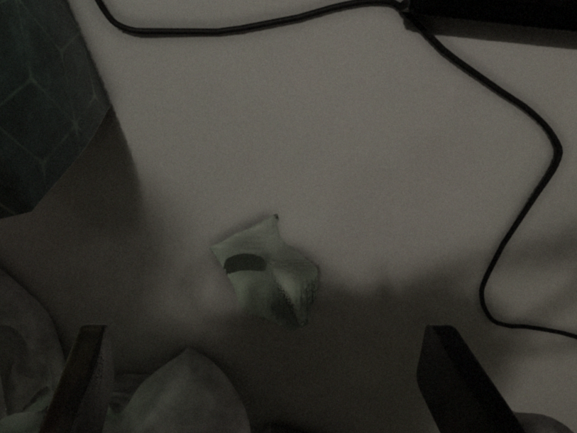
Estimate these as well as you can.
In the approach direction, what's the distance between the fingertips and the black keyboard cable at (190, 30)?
~193 millimeters
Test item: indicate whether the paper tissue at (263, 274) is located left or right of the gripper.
right
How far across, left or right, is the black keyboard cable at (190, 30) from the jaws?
left 30 millimeters
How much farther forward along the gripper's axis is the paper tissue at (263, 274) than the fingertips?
~216 millimeters
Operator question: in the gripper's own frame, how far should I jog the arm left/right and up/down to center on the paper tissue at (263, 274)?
right 24 millimeters, down 136 millimeters
